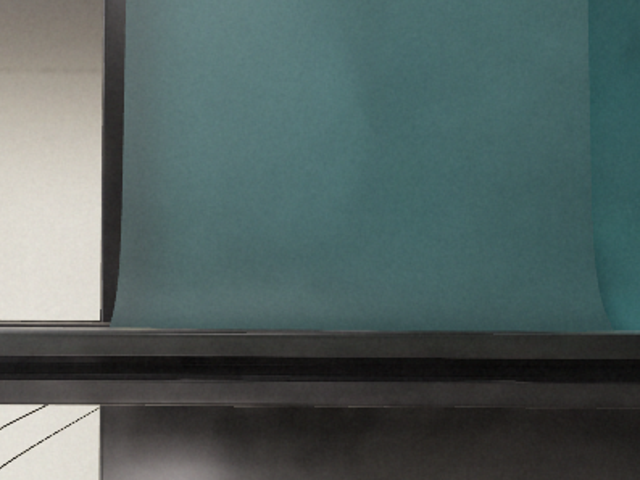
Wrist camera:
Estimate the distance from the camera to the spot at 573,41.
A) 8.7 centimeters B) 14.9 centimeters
B
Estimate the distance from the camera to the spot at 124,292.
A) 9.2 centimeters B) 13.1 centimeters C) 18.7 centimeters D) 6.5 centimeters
B
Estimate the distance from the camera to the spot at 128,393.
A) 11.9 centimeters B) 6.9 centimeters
A
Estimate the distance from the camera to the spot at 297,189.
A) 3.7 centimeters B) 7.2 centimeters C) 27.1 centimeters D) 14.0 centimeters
D
